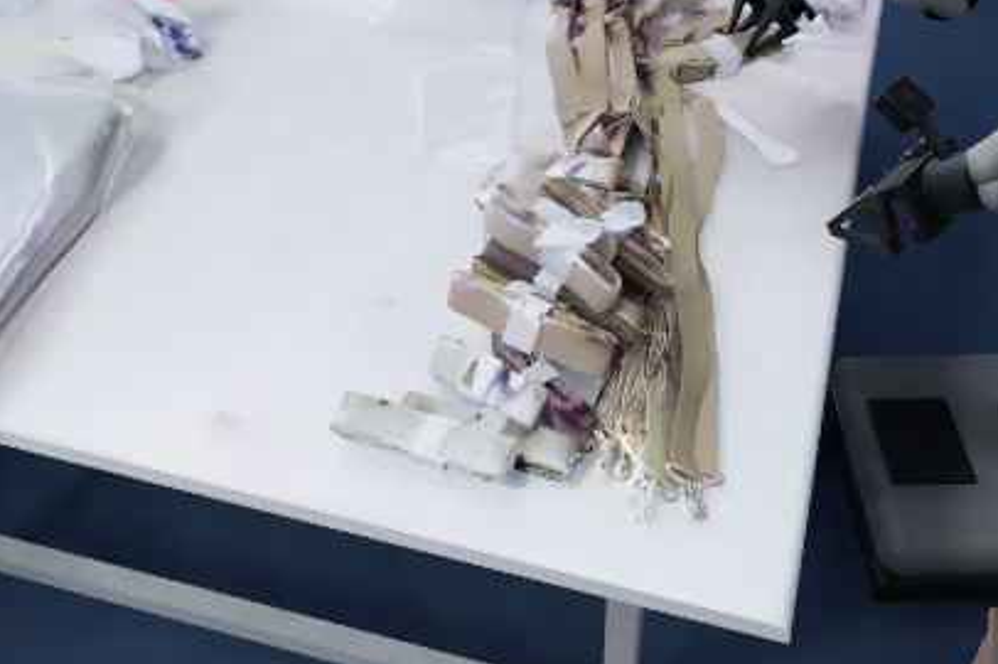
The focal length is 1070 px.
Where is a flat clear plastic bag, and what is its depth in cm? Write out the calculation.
Location: (465, 116)
Edges: (417, 119), (518, 119)
Size in pixels = 518 - 417 = 101 px
Real size ~ 15.2 cm
Depth = focal length * real size / size in pixels = 1070 * 15.2 / 101 = 161.0 cm
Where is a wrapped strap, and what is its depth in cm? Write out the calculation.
Location: (549, 239)
Edges: (491, 190), (621, 284)
Size in pixels = sqrt((621 - 491)**2 + (284 - 190)**2) = 160 px
Real size ~ 18.2 cm
Depth = focal length * real size / size in pixels = 1070 * 18.2 / 160 = 121.7 cm
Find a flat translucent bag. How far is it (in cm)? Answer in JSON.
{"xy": [492, 23], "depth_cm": 184.5}
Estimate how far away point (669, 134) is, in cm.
156.6
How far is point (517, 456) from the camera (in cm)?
110.2
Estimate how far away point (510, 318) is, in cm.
114.0
